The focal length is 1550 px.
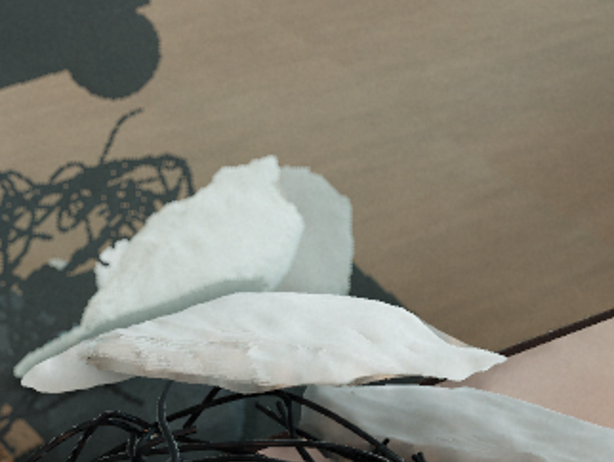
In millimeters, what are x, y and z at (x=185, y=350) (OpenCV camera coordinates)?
(-83, 82, 1078)

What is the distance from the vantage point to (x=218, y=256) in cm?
112.9

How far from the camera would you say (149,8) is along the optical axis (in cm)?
102.1

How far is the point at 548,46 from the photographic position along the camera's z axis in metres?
1.19

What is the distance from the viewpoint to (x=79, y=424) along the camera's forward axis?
42.67 inches

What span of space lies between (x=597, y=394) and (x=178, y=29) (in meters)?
0.58

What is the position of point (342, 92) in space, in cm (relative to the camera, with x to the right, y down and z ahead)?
(2.6, -9.9, 111.8)

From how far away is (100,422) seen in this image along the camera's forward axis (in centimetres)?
108.7

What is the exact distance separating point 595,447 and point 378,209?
250mm

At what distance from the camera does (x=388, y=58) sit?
112.4 centimetres

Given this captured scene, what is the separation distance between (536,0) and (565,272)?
254 millimetres

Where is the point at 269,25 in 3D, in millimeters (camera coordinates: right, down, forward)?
(-25, -139, 1068)

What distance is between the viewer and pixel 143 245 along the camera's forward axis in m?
1.09

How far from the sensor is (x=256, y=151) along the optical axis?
110.6 cm

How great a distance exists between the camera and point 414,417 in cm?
111.5

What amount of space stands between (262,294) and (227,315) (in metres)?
0.04
